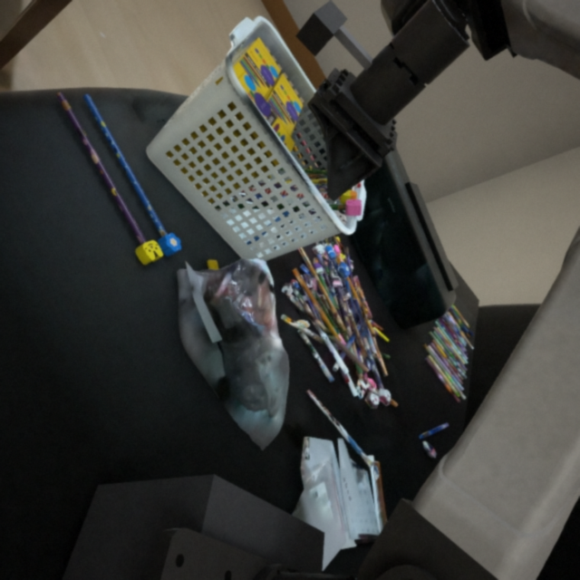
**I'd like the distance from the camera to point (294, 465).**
0.527 meters or so.

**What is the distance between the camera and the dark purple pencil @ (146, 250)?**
0.464 meters or so.

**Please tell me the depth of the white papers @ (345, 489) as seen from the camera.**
Depth: 0.528 meters.

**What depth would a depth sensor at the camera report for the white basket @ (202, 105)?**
The depth is 0.467 meters.

